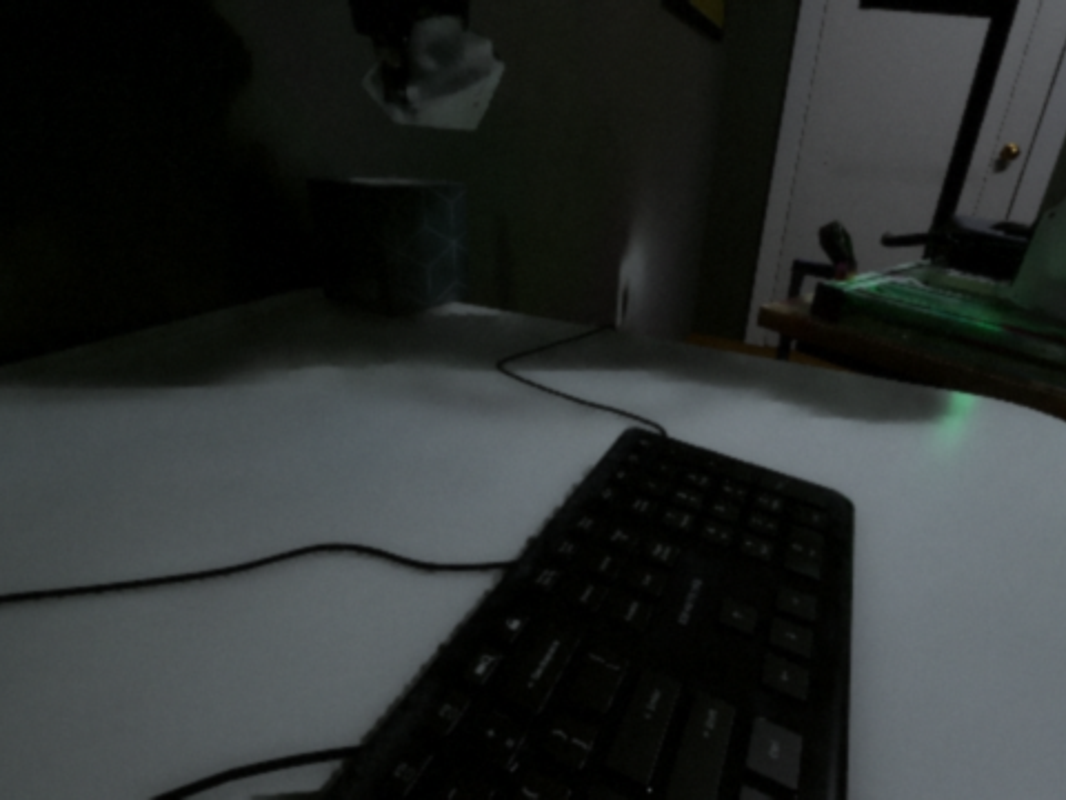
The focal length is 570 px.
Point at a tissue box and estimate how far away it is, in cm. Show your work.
Pixel: (358, 232)
Opposite edges: (318, 248), (468, 241)
Size in pixels = √((468 - 318)² + (248 - 241)²) = 150 px
Real size ≈ 16.0 cm
Distance = focal length × real size / size in pixels = 570 × 16.0 / 150 = 60.8 cm
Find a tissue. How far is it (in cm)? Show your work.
Pixel: (445, 72)
Opposite edges: (399, 123), (481, 33)
Size in pixels = √((481 - 399)² + (123 - 33)²) = 122 px
Real size ≈ 9.8 cm
Distance = focal length × real size / size in pixels = 570 × 9.8 / 122 = 45.8 cm
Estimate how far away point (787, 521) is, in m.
0.291
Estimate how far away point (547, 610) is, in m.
0.221
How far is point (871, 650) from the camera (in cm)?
24.1
